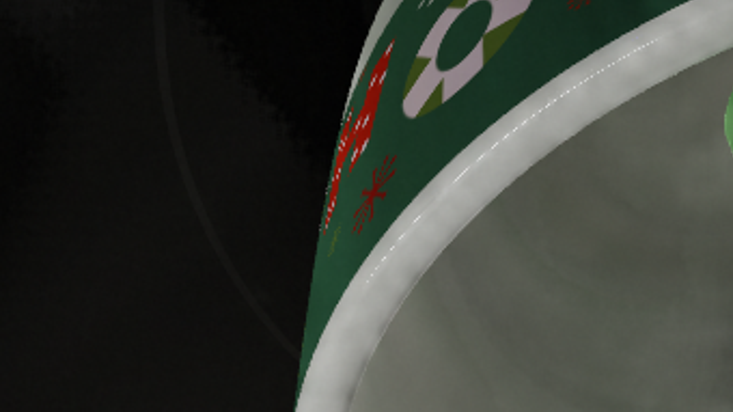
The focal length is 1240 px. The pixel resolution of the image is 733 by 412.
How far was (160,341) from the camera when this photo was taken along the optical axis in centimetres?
22.6

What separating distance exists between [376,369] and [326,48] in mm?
58

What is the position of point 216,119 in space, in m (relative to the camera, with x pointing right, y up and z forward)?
(-0.024, 0.014, 0.198)

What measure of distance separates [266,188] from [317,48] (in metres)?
0.028

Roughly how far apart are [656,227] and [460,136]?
10.8 centimetres

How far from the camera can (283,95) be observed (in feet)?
0.641

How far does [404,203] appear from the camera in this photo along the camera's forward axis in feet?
0.323

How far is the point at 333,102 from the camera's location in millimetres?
196

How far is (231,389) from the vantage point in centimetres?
23.2

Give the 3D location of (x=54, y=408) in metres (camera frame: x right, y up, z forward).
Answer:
(-0.059, -0.038, 0.236)

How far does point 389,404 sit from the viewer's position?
0.513 ft

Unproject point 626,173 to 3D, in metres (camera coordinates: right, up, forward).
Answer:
(0.040, 0.005, 0.192)

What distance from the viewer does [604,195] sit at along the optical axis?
0.635 ft

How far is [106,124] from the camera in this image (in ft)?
0.654

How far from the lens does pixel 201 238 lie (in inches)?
8.34
